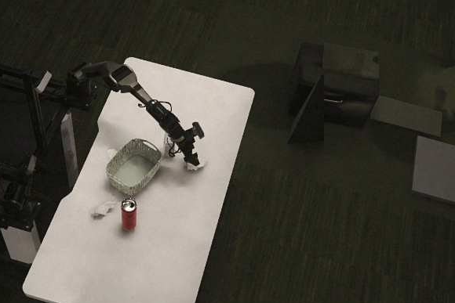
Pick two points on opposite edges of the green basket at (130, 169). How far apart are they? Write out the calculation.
Real size ≈ 16.8 cm
Edges: (118, 150), (149, 180)
Apparent size = √((149 - 118)² + (180 - 150)²) = 43 px
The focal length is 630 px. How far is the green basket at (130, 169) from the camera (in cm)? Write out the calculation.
Depth = focal length · real size / apparent size = 630 · 16.8 / 43 = 246.1 cm
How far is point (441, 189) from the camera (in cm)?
352.0
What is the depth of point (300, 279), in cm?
317.3
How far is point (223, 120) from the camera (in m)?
2.712
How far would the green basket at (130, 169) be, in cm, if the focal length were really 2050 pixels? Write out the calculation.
Depth = focal length · real size / apparent size = 2050 · 16.8 / 43 = 800.9 cm
